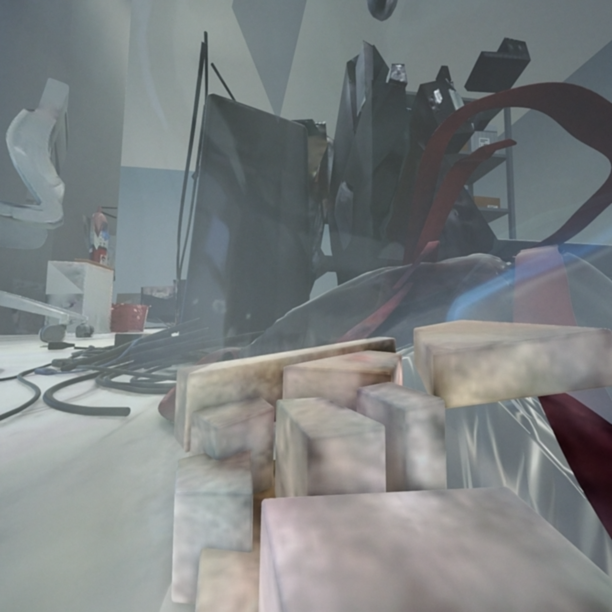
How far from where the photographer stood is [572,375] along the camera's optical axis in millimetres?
68

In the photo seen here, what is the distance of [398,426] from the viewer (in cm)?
6.2

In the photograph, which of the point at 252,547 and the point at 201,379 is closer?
the point at 252,547

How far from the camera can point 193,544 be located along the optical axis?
6.8cm

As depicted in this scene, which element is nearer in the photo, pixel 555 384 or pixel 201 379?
pixel 555 384

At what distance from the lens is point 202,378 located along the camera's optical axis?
3.95 inches

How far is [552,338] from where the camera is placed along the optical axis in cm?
6.8

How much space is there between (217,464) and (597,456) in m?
0.117

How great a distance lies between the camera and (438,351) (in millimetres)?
69

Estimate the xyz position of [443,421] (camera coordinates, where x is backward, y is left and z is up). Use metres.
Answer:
(-0.061, -0.032, -0.027)

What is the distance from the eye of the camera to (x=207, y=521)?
0.068 meters

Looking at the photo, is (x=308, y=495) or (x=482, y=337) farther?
(x=482, y=337)

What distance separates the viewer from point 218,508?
0.221ft

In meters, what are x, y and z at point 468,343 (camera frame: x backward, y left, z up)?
(-0.073, -0.045, -0.010)

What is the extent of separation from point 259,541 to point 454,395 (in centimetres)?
6.4

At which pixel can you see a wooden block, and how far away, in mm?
(218, 426), 84 mm

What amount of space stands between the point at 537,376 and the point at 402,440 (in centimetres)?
4.0

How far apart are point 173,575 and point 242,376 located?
5.7cm
